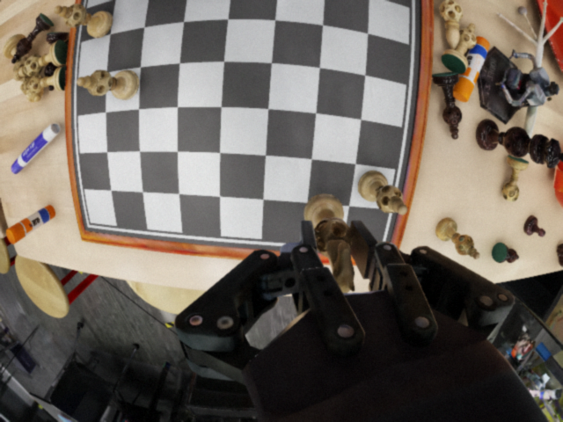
(1) how do i move the hand so it points straight at the white branched stick at 499,14, left/right and up/down
Use a full sentence.
Solution: To aim the arm at the white branched stick at 499,14, jog it 8.8 inches to the right and 9.2 inches up.
(2) What's the remaining forward stroke to the white branched stick at 499,14? Use a full sentence.
Solution: Projected onto the approach axis, the distance from the fingertips to the white branched stick at 499,14 comes to 3.4 inches.
